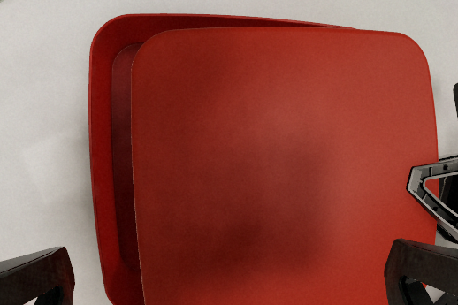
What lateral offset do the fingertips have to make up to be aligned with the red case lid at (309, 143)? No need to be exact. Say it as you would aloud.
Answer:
Four centimetres to the right
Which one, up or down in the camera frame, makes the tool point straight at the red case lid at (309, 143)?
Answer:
Up
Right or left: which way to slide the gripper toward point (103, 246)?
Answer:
Left
